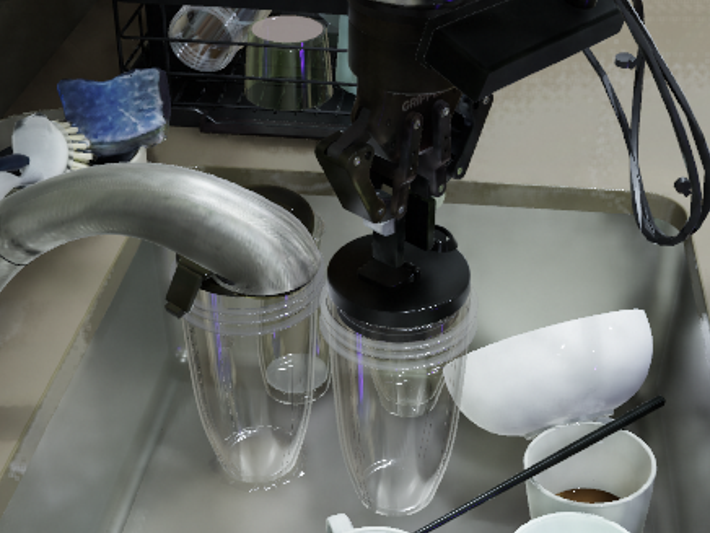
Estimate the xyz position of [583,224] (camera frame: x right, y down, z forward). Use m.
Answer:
(0.177, -0.033, 0.970)

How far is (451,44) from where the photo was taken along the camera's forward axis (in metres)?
0.631

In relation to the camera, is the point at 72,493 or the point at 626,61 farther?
the point at 72,493

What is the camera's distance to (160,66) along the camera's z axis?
3.526ft

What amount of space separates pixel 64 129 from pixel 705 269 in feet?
1.478

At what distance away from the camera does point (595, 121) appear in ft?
3.432

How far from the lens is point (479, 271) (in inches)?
39.38

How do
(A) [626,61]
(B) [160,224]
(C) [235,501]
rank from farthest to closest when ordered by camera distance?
(C) [235,501], (A) [626,61], (B) [160,224]

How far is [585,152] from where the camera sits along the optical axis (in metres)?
0.997

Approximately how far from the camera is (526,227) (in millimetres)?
977

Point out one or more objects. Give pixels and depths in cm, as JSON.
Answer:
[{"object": "clear jar", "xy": [403, 388], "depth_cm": 81.8}]

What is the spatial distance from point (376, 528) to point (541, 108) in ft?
1.388

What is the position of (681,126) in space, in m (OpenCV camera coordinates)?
(0.177, -0.076, 0.677)

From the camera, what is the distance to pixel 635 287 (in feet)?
3.251

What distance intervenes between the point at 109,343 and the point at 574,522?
0.347m

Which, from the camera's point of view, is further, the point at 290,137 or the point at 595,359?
the point at 290,137

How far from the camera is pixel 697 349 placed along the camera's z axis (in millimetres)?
870

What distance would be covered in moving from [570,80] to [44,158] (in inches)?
18.97
